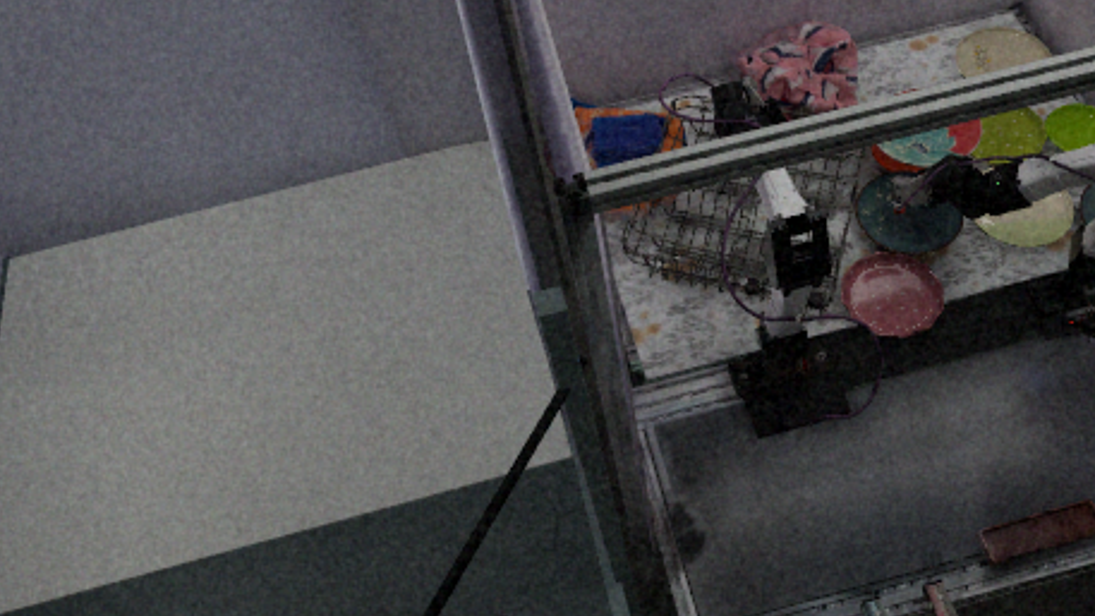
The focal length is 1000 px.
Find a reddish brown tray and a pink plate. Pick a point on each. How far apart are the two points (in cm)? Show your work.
Reddish brown tray: pixel (1002, 535), depth ≈ 168.7 cm
Pink plate: pixel (894, 300), depth ≈ 196.4 cm
Difference across the image ≈ 39.4 cm
Depth difference = 196.4 − 168.7 = 27.7 cm
Straight-line distance = √(difference across the image² + depth difference²) = √(39.4² + 27.7²) = 48.2 cm
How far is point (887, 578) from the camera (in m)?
1.742
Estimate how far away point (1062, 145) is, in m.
2.149
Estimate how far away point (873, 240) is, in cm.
202.5
